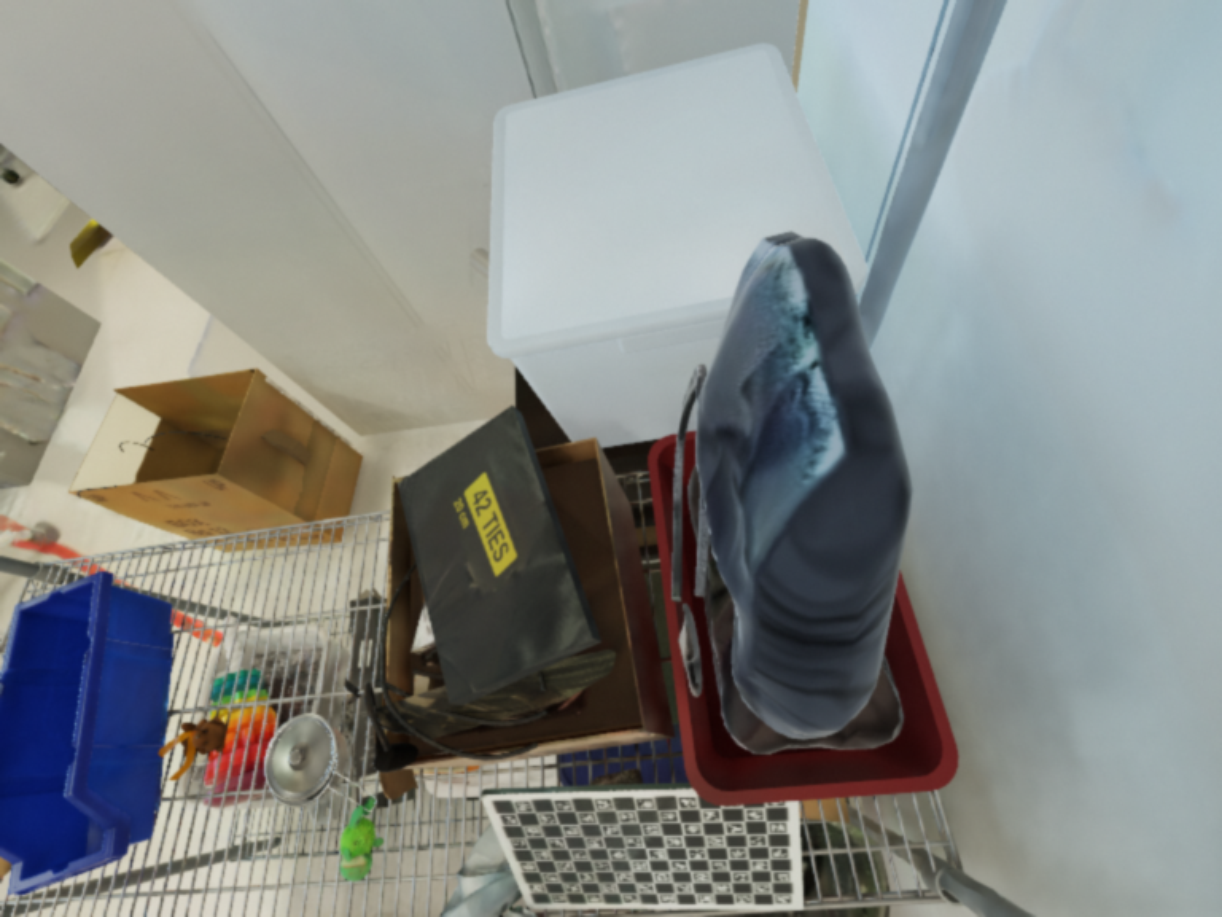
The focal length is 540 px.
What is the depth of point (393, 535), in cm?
61.5
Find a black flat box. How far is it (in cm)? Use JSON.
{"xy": [500, 564], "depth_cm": 51.2}
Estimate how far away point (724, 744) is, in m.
0.641
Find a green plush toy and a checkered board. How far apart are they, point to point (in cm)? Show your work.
Green plush toy: pixel (350, 846), depth ≈ 63.8 cm
Checkered board: pixel (632, 866), depth ≈ 55.4 cm
Difference in the image plane ≈ 33.1 cm
Depth difference = 63.8 - 55.4 = 8.4 cm
Total distance = √(difference in the image plane² + depth difference²) = √(33.1² + 8.4²) = 34.1 cm
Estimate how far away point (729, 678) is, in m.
0.466
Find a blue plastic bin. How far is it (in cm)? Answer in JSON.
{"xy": [88, 772], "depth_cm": 64.7}
